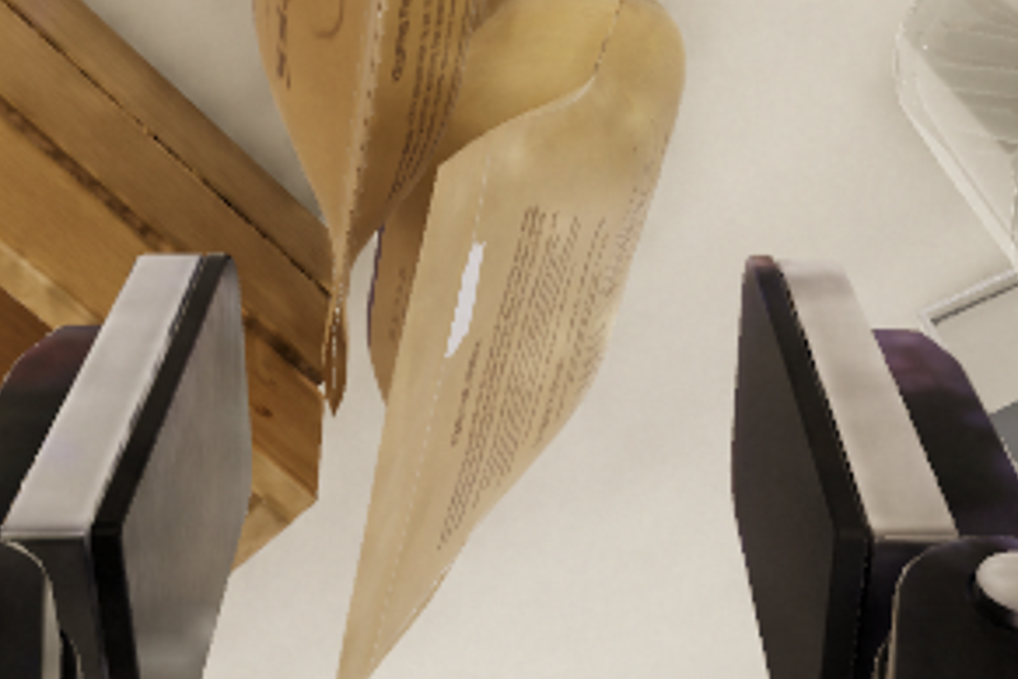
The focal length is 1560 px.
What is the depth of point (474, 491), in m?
0.348
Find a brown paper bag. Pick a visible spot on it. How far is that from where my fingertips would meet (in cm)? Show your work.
Where the fingertips would meet: at (489, 364), depth ≈ 12.1 cm
Brown paper bag: at (543, 113), depth ≈ 31.1 cm
Forward = object depth − fingertip depth = 31.1 − 12.1 = 19.0 cm
Right of the fingertips ≈ 0.8 cm
Down from the fingertips ≈ -3.5 cm
Distance = √(forward² + right² + down²) = √(19.0² + 0.8² + (-3.5)²) = 19.3 cm
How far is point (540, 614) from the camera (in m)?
0.535
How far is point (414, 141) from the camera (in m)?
0.305
